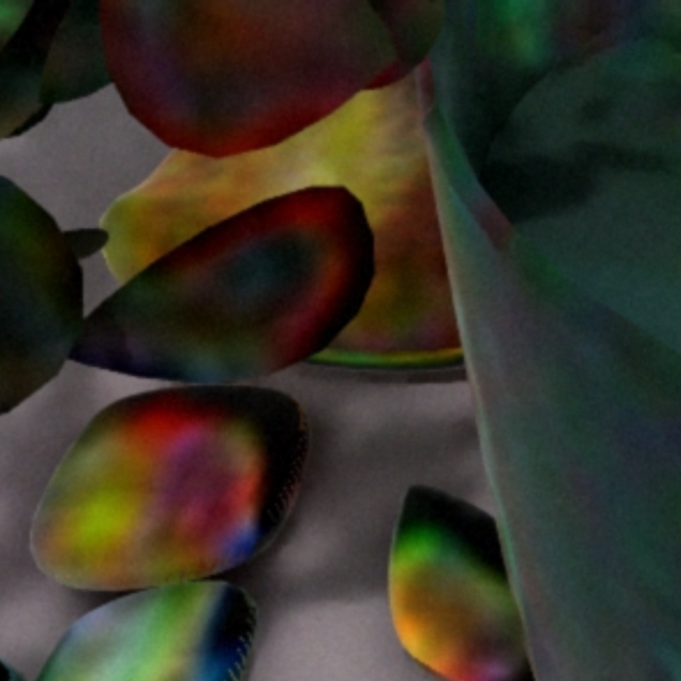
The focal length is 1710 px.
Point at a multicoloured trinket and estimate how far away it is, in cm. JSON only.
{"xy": [195, 469], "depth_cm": 29.1}
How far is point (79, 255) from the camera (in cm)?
18.5
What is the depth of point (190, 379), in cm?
19.2
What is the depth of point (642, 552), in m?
0.18
